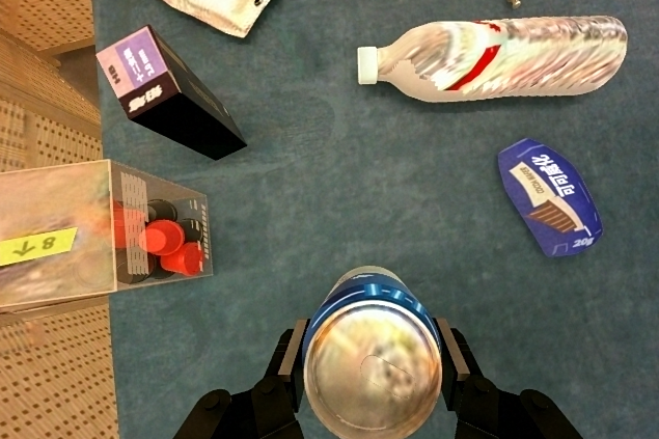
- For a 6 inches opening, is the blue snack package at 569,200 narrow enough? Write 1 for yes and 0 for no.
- 1
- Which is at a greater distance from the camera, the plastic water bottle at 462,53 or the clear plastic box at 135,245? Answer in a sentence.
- Of the plastic water bottle at 462,53 and the clear plastic box at 135,245, the one with the larger depth is the plastic water bottle.
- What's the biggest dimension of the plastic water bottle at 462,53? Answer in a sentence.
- Measured end to end, the plastic water bottle at 462,53 is approximately 8.3 inches.
